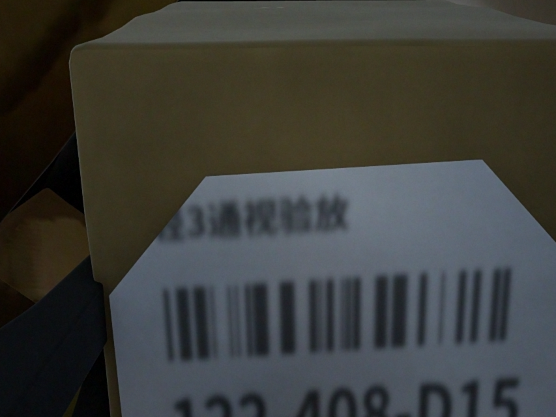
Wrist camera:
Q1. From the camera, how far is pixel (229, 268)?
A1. around 4 inches

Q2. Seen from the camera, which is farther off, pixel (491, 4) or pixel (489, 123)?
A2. pixel (491, 4)

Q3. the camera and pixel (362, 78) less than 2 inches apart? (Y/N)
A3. N

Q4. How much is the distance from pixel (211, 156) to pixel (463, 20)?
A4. around 2 inches

